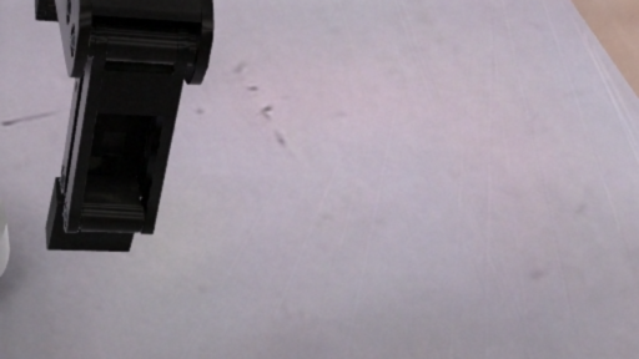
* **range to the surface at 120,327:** 42 cm.
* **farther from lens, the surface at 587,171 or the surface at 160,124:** The surface at 587,171.
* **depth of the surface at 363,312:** 43 cm.
